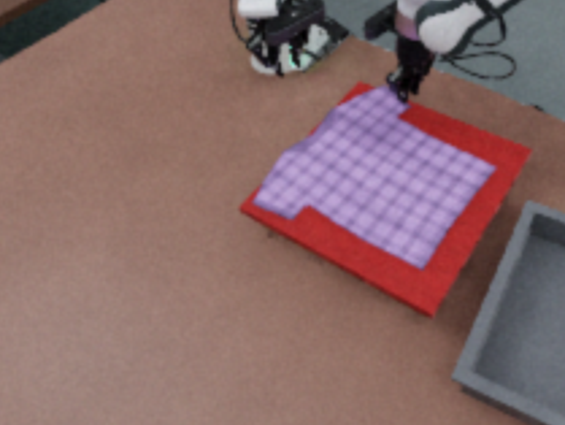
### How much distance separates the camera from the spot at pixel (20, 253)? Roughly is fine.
1.3 metres

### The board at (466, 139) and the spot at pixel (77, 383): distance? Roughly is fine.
0.9 metres

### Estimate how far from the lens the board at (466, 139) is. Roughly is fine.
1.2 metres

